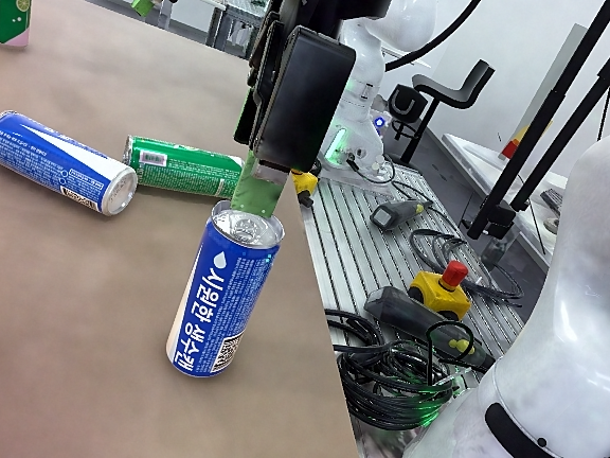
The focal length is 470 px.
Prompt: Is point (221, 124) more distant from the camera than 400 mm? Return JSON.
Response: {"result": true}

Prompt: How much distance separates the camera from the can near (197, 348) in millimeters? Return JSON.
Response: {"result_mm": 346}

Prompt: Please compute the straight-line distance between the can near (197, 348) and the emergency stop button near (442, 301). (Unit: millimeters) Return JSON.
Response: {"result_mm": 481}

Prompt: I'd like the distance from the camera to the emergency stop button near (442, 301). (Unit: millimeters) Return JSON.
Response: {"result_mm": 726}

